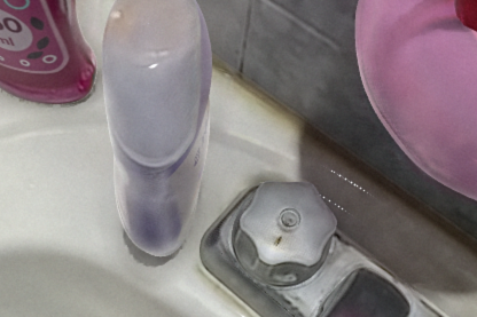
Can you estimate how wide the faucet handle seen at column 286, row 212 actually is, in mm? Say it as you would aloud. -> forty-six millimetres
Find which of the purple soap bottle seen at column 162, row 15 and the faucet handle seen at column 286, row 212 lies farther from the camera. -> the faucet handle
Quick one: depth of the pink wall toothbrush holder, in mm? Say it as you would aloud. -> one hundred sixty-six millimetres
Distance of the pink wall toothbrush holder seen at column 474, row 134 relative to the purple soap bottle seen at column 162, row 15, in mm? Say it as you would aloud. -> ninety-six millimetres
